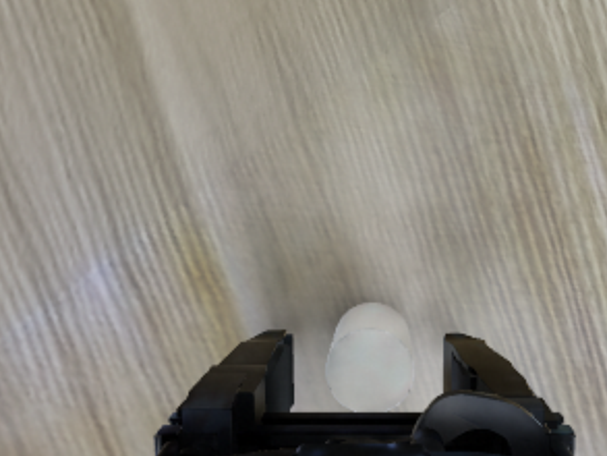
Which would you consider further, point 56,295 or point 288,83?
point 56,295

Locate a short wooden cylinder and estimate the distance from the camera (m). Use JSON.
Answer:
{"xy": [365, 382], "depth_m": 0.150}

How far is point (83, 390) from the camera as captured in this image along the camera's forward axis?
20.2 cm

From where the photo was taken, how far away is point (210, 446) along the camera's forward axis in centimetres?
11.1

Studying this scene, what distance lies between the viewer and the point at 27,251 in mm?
199

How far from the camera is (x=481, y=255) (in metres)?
0.168

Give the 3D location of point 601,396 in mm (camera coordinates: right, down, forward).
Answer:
(116, 66, 166)

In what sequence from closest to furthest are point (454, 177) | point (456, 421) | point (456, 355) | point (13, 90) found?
1. point (456, 421)
2. point (456, 355)
3. point (454, 177)
4. point (13, 90)

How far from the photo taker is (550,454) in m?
0.097

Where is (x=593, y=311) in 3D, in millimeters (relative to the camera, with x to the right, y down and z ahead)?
(111, 32, 163)

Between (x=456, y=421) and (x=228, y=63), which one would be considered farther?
(x=228, y=63)

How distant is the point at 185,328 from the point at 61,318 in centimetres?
4.9

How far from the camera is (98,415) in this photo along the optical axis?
202 mm

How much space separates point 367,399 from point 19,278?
5.62 inches

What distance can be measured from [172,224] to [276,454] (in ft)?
0.367

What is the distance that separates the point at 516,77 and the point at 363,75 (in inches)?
2.22

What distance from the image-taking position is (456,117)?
0.538 feet

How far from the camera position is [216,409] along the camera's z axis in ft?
0.363
